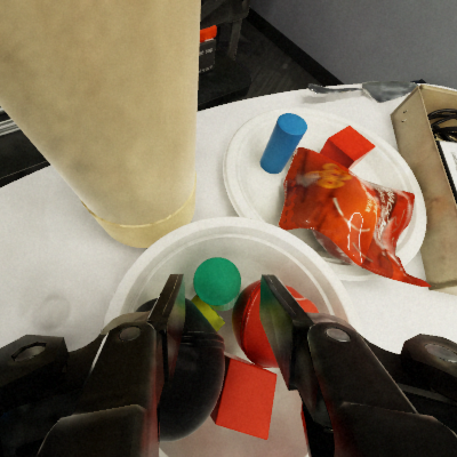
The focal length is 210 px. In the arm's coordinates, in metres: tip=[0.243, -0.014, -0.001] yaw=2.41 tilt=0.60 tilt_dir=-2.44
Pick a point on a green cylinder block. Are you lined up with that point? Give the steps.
Green cylinder block: at (216, 271)
Where the gripper would land if lowered vertically: (214, 301)
Gap right in the image ≈ 0.002 m
Gap up in the image ≈ 0.018 m
Image right, in the arm's axes = (cos(yaw), sin(yaw)) = (cos(2.41), sin(2.41)) = (-0.744, 0.668)
Image up, in the arm's axes = (-sin(yaw), cos(yaw)) = (-0.668, -0.744)
Move = gap right · image right + gap up · image up = 0.002 · (-0.744, 0.668) + 0.018 · (-0.668, -0.744) = (-0.014, -0.012) m
Target = tip + move = (0.243, -0.014) + (-0.014, -0.012) = (0.229, -0.026) m
Distance to move = √((-0.014)² + (-0.012)²) = 0.018 m
Lined up (within 0.02 m)? 0.018 < 0.02, so yes
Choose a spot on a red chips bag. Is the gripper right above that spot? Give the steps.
Red chips bag: at (314, 184)
Where the gripper would land if lowered vertically: (214, 301)
Gap right in the image ≈ 0.098 m
Gap up in the image ≈ 0.109 m
Image right, in the arm's axes = (cos(yaw), sin(yaw)) = (cos(2.41), sin(2.41)) = (-0.744, 0.668)
Image up, in the arm's axes = (-sin(yaw), cos(yaw)) = (-0.668, -0.744)
Move = gap right · image right + gap up · image up = 0.098 · (-0.744, 0.668) + 0.109 · (-0.668, -0.744) = (-0.146, -0.016) m
Target = tip + move = (0.243, -0.014) + (-0.146, -0.016) = (0.097, -0.030) m
Distance to move = √((-0.146)² + (-0.016)²) = 0.147 m
Lined up (within 0.02 m)? 0.147 ≥ 0.02, so no
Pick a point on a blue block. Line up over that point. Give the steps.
Blue block: at (291, 122)
Where the gripper would land if lowered vertically: (214, 301)
Gap right in the image ≈ 0.075 m
Gap up in the image ≈ 0.162 m
Image right, in the arm's axes = (cos(yaw), sin(yaw)) = (cos(2.41), sin(2.41)) = (-0.744, 0.668)
Image up, in the arm's axes = (-sin(yaw), cos(yaw)) = (-0.668, -0.744)
Move = gap right · image right + gap up · image up = 0.075 · (-0.744, 0.668) + 0.162 · (-0.668, -0.744) = (-0.164, -0.070) m
Target = tip + move = (0.243, -0.014) + (-0.164, -0.070) = (0.079, -0.084) m
Distance to move = √((-0.164)² + (-0.070)²) = 0.178 m
Lined up already (within 0.02 m)? 0.178 ≥ 0.02, so no
